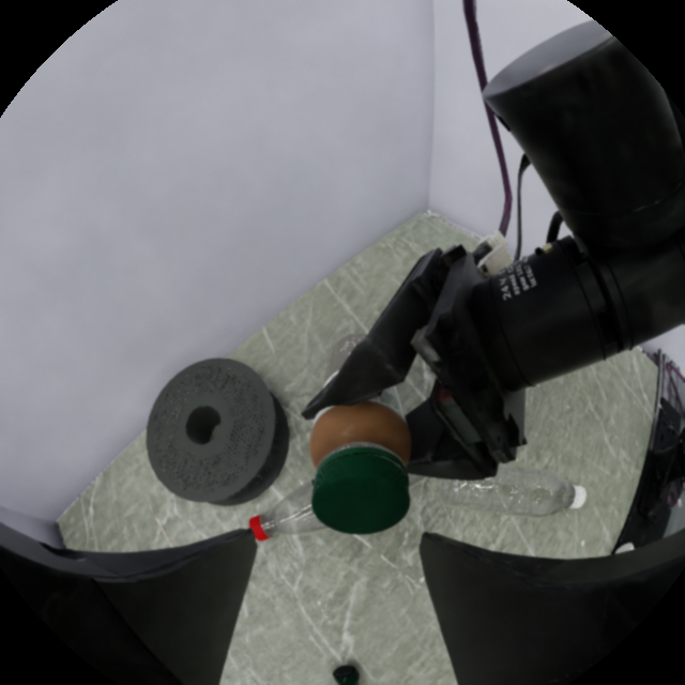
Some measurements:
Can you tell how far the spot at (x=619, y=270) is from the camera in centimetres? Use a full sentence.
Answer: Looking through the camera, the spot at (x=619, y=270) is about 6.1 cm away.
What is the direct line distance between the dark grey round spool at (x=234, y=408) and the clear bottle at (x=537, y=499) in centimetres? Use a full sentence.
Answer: The distance of the dark grey round spool at (x=234, y=408) from the clear bottle at (x=537, y=499) is about 38.1 cm.
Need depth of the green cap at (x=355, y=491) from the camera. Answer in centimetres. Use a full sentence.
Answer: Looking through the camera, the green cap at (x=355, y=491) is about 9.4 cm away.
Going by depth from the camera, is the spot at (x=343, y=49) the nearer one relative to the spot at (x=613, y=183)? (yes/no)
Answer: no
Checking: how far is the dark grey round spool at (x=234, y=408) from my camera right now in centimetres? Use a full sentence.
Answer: The depth of the dark grey round spool at (x=234, y=408) is 32.9 cm.
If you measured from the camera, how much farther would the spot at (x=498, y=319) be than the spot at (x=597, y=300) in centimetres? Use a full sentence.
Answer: The difference in camera distance, the spot at (x=498, y=319) minus the spot at (x=597, y=300), is 3.0 cm.
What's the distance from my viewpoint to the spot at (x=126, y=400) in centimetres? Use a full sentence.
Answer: The distance between the lens and the spot at (x=126, y=400) is 35.3 cm.
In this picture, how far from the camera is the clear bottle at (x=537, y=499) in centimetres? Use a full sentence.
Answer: As far as I can tell, the clear bottle at (x=537, y=499) is 23.1 cm from the camera.
